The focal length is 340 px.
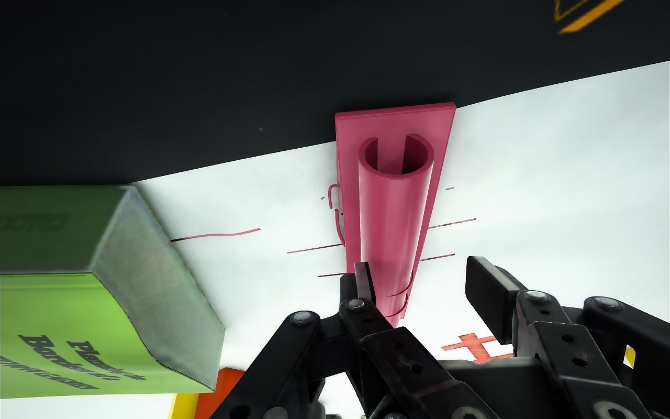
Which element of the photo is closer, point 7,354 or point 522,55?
point 522,55

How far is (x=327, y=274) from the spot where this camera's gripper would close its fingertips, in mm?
74

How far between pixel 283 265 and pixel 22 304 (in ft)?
0.392

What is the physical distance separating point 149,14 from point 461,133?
0.383 feet

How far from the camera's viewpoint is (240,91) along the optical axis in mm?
118

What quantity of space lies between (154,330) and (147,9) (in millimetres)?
137

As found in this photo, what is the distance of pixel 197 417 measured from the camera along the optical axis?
35.0 centimetres

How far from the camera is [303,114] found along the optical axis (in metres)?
0.126

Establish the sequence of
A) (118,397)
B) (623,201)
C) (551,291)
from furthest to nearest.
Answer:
1. (118,397)
2. (551,291)
3. (623,201)

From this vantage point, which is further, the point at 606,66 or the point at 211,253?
the point at 211,253

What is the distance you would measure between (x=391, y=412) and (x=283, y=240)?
12.7cm

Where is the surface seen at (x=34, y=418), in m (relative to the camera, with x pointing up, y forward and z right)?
(-0.315, 0.508, -0.454)

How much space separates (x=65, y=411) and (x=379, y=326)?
0.613 metres

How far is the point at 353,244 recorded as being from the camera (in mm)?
183

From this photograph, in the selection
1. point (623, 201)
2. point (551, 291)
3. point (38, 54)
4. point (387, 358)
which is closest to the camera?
point (387, 358)

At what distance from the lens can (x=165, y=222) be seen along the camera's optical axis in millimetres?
174

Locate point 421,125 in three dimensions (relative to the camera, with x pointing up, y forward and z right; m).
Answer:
(0.031, 0.126, 0.032)

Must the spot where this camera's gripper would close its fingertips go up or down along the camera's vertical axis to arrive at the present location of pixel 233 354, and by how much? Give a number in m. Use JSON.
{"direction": "down", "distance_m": 0.111}

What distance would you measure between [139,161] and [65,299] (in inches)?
2.38

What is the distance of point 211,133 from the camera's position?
0.131 meters

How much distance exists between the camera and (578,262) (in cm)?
22.1

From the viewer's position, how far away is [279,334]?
0.331ft

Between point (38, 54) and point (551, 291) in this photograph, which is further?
point (551, 291)

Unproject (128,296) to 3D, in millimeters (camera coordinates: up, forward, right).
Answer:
(-37, 141, -87)

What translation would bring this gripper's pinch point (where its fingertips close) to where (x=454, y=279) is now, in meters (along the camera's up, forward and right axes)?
(-0.017, 0.071, 0.044)

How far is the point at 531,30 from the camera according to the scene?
0.349 ft

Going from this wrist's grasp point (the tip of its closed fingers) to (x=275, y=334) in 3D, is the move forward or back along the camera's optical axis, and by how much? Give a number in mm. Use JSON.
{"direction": "back", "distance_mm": 61}
